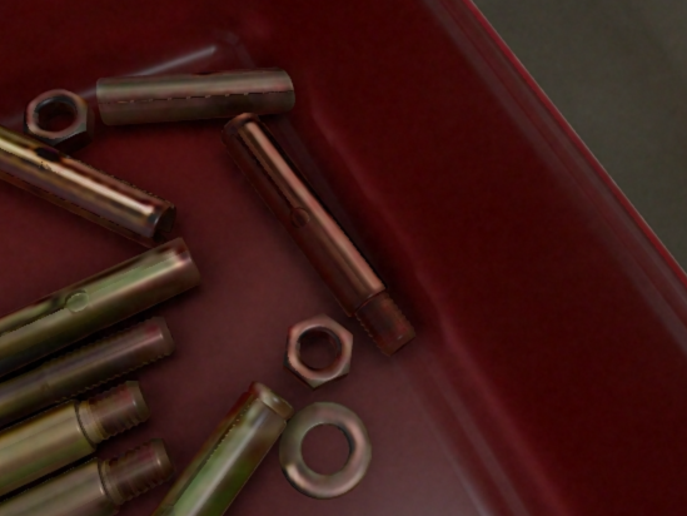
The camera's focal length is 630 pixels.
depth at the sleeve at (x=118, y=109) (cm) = 12.3
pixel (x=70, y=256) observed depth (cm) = 11.9
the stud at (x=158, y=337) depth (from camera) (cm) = 10.9
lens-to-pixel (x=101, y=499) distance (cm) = 9.7
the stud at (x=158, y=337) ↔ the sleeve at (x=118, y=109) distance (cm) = 4.7
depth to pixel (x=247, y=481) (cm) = 10.8
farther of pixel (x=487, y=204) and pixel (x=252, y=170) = pixel (x=252, y=170)
